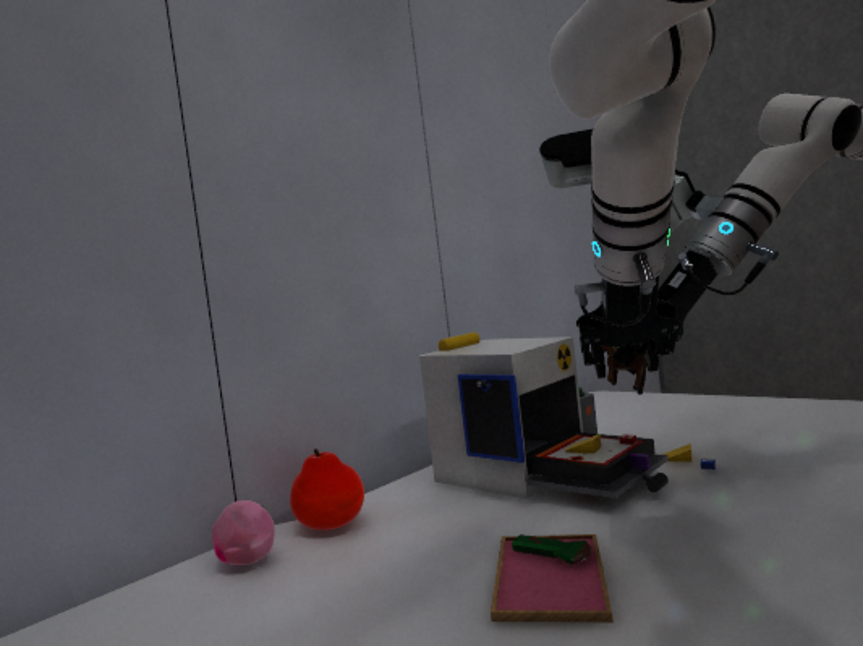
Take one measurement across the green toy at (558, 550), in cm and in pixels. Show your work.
True size: about 7.1 cm
Opposite edges: (511, 545), (589, 554)
Apparent size = sqrt((589 - 511)^2 + (554 - 545)^2) = 79 px
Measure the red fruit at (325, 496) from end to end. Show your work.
True size: about 8.0 cm
Opposite edges: (309, 527), (344, 463)
Apparent size = sqrt((344 - 309)^2 + (527 - 463)^2) = 73 px
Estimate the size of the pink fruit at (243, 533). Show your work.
True size: about 6.2 cm
Opposite edges: (243, 500), (243, 565)
Apparent size = 565 - 500 = 65 px
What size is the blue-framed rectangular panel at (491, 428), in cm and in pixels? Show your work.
True size: about 10.1 cm
Opposite edges: (486, 374), (495, 459)
Apparent size = sqrt((495 - 486)^2 + (459 - 374)^2) = 85 px
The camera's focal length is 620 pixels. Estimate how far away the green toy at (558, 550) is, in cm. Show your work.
Distance from the camera = focal length * true size / apparent size = 620 * 7.1 / 79 = 55.7 cm
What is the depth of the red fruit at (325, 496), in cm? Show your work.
Distance from the camera = focal length * true size / apparent size = 620 * 8.0 / 73 = 67.9 cm
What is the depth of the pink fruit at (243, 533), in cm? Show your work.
Distance from the camera = focal length * true size / apparent size = 620 * 6.2 / 65 = 59.1 cm
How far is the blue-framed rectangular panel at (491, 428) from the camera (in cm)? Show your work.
Distance from the camera = focal length * true size / apparent size = 620 * 10.1 / 85 = 73.7 cm
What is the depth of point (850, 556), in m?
0.514
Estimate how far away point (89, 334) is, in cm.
61.8
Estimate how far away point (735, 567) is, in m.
0.518
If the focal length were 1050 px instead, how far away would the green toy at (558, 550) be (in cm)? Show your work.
Distance from the camera = focal length * true size / apparent size = 1050 * 7.1 / 79 = 94.4 cm
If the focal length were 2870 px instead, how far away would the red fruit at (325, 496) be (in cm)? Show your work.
Distance from the camera = focal length * true size / apparent size = 2870 * 8.0 / 73 = 314.5 cm
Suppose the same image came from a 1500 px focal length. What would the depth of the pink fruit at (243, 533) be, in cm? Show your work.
Distance from the camera = focal length * true size / apparent size = 1500 * 6.2 / 65 = 143.1 cm
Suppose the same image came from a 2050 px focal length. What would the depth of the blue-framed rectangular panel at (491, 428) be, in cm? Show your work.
Distance from the camera = focal length * true size / apparent size = 2050 * 10.1 / 85 = 243.6 cm
